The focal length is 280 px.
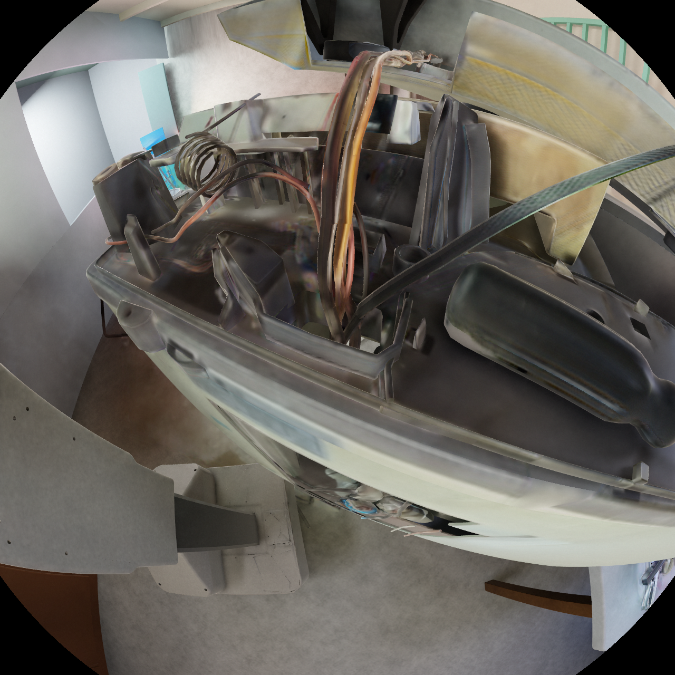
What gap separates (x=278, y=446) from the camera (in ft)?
1.03

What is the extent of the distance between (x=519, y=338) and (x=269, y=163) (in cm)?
8.4

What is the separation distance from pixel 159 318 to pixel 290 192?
91 millimetres

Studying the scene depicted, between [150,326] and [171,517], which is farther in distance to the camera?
[171,517]

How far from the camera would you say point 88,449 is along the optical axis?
235 mm

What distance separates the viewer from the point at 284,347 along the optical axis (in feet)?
0.29

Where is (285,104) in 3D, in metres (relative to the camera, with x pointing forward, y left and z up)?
(0.080, 0.019, 0.087)

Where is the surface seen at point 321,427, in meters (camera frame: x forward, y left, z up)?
(0.082, 0.005, -0.027)

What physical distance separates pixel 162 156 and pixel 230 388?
0.330 feet

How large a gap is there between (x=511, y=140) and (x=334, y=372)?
121 mm

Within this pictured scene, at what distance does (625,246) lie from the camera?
230 millimetres

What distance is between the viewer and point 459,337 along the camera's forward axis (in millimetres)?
74

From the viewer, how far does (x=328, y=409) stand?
0.08 metres

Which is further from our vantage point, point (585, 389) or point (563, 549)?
point (563, 549)

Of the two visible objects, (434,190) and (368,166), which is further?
(368,166)

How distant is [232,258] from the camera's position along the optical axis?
85 mm

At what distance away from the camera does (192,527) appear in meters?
0.44

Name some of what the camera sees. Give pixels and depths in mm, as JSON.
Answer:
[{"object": "flat cable", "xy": [433, 263], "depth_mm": 70}, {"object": "black handled screwdriver", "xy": [597, 375], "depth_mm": 51}]
